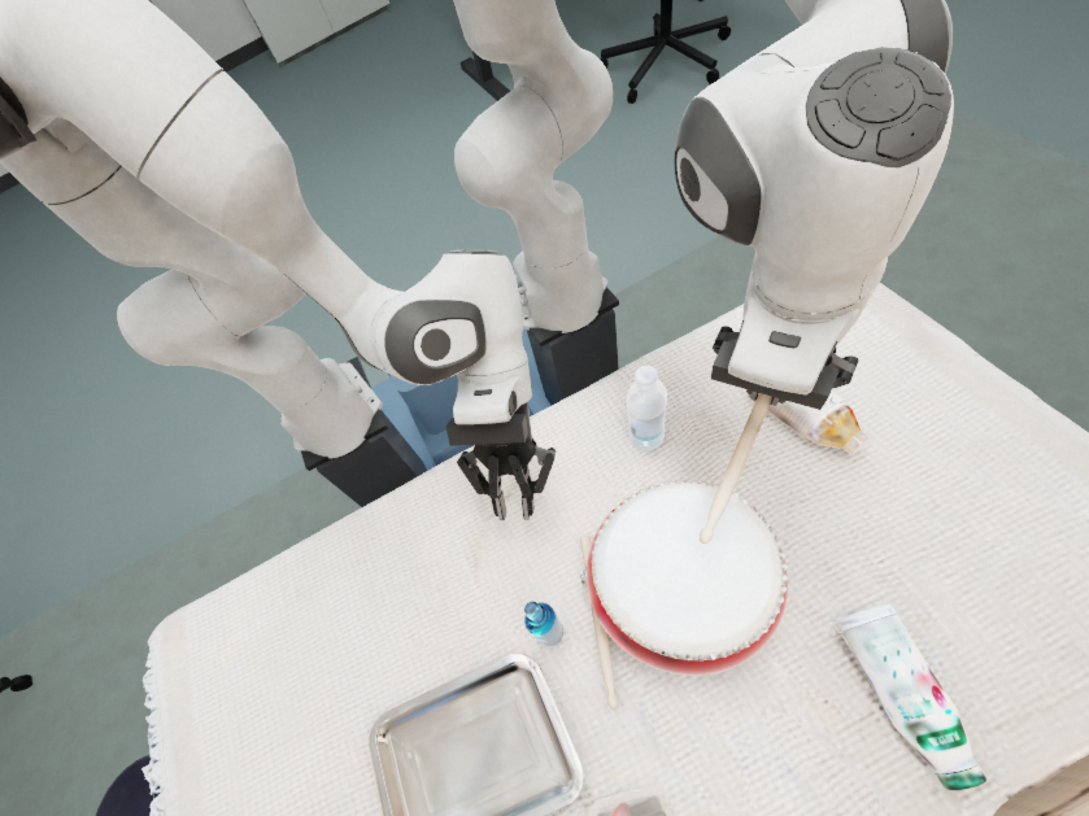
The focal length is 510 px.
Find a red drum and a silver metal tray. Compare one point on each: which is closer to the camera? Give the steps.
Red drum: at (661, 612), depth ≈ 57.9 cm
Silver metal tray: at (443, 801), depth ≈ 65.9 cm
Comparison: 57.9 < 65.9
Closer: red drum
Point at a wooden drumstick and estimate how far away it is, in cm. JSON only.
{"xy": [736, 458], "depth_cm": 56.1}
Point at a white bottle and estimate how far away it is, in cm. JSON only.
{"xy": [902, 684], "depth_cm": 55.5}
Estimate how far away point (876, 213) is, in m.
0.289
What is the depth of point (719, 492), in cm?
55.6
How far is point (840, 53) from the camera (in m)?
0.323
